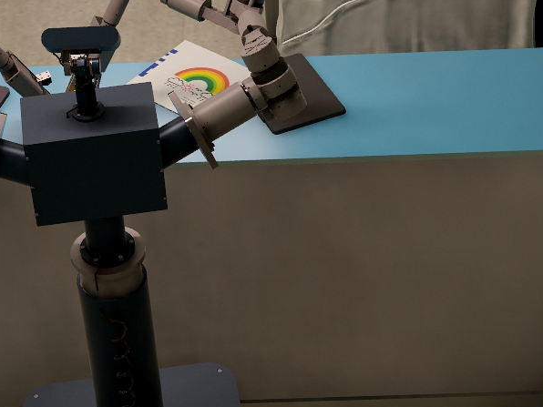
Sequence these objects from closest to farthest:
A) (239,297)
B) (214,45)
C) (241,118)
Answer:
(241,118) → (239,297) → (214,45)

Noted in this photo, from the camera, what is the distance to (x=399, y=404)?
4.78m

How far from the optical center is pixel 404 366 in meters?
4.70

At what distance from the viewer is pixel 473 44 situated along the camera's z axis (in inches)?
185.97

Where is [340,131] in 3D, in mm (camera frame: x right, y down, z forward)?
(162, -169, 4324)

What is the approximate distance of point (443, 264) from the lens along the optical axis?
14.675 feet

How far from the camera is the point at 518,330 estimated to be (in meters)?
4.62

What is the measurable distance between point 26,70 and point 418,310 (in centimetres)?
113.5

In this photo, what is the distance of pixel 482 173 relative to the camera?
4287 millimetres

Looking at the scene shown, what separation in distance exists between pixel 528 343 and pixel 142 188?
4.334 ft

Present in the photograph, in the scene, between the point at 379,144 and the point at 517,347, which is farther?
the point at 517,347

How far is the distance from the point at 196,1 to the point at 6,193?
0.65 m

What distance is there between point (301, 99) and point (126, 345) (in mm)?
693

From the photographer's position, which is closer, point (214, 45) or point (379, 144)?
point (379, 144)

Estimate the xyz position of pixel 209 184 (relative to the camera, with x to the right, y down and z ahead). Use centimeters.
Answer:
(-14.6, -4.5, 431.2)

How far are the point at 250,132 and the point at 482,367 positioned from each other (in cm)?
90.8

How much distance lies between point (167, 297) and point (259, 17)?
2.916ft

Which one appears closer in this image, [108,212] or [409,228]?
[108,212]

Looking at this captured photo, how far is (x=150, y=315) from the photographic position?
408.5 centimetres

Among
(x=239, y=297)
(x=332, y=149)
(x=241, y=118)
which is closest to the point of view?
(x=241, y=118)

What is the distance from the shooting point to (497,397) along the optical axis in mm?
4756

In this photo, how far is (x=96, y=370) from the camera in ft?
13.57

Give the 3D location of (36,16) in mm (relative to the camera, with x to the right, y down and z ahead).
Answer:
(-799, -636, 6269)
